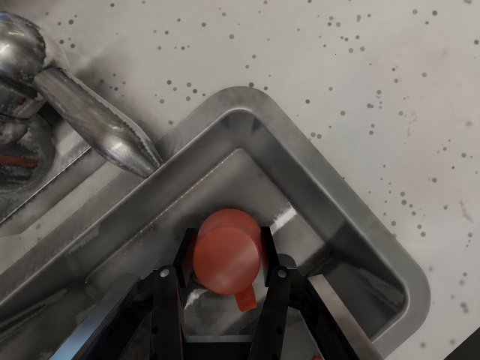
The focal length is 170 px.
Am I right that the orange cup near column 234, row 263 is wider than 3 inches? No
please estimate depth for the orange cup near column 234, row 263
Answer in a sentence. Relative to the camera, the orange cup near column 234, row 263 sits at a depth of 4 inches.
